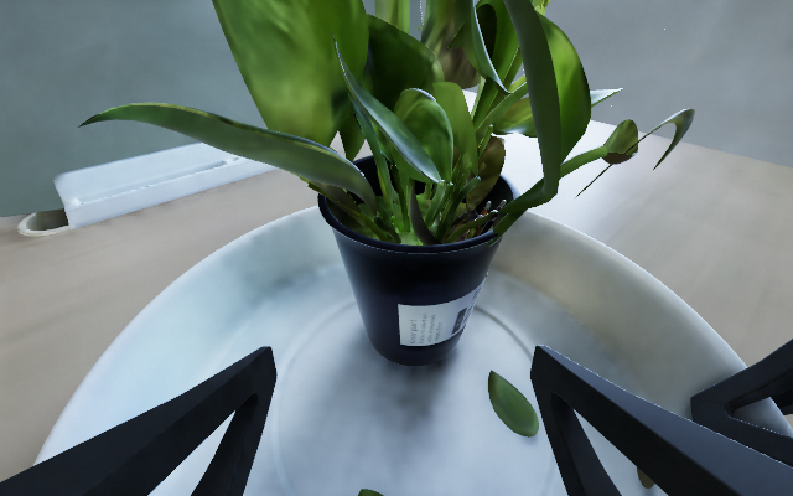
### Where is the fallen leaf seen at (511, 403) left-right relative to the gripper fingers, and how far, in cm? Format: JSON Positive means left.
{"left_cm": -5.9}

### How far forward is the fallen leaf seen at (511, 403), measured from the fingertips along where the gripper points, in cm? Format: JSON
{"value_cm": 3.8}

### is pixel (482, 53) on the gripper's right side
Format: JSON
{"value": true}

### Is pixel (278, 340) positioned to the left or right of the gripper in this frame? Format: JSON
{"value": "left"}

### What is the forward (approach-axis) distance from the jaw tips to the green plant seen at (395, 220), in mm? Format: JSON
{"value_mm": 65}

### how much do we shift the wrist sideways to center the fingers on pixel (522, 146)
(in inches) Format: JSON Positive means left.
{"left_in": -7.0}

